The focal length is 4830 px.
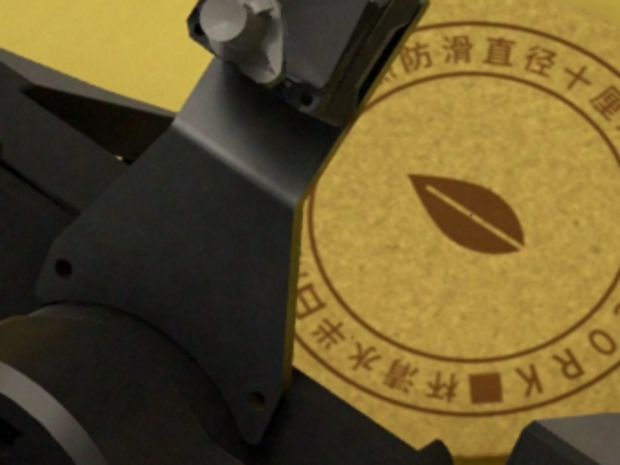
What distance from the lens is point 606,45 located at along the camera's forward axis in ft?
3.034

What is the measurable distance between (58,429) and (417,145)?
18.8 centimetres

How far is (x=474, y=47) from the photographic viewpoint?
925mm

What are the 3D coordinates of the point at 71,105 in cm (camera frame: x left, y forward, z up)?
(4.2, 84.5, 2.2)

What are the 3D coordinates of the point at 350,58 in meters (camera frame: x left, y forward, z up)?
(-0.006, 0.749, 0.027)

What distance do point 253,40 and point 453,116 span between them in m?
0.180

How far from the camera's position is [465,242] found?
0.907 metres

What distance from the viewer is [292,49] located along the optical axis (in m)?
0.748

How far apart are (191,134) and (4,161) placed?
44 millimetres

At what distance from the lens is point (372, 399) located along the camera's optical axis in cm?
89.3

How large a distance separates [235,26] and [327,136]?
0.117ft

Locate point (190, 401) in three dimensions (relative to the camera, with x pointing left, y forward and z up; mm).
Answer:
(19, 778, -27)

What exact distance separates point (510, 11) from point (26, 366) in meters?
0.208

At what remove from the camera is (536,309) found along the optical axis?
90.0 cm

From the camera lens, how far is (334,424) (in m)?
0.778

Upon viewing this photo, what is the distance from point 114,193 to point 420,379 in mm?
127

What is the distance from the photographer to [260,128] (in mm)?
769

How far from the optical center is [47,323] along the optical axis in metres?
0.764

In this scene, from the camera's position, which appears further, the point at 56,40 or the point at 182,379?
the point at 56,40
